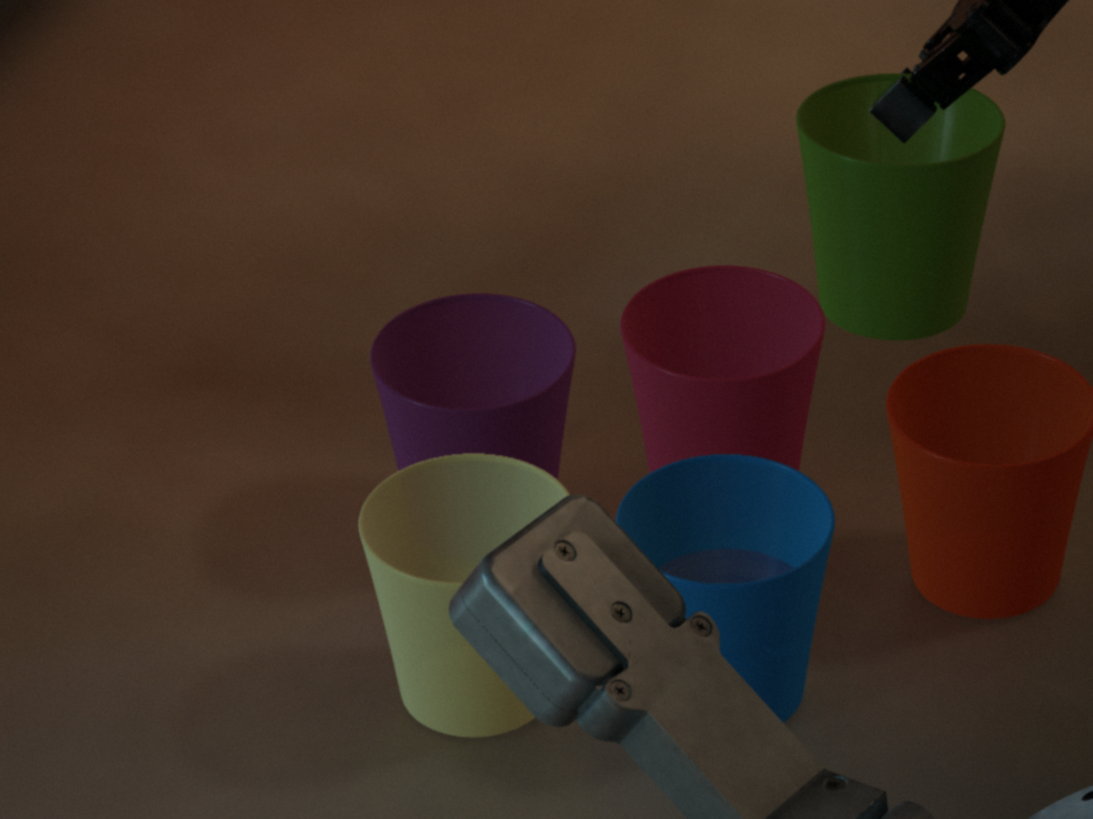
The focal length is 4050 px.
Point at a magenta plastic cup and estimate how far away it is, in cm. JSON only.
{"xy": [734, 322], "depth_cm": 158.6}
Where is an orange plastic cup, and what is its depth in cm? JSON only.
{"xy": [970, 493], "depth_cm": 147.4}
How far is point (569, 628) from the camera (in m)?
0.965
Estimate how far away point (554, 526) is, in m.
0.979
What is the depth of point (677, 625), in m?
0.979
